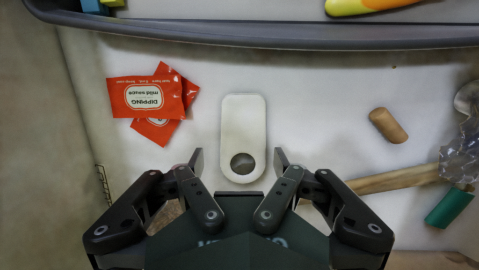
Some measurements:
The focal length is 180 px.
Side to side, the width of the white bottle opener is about 47 mm.
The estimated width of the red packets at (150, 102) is 40 mm.
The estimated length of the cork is 44 mm.
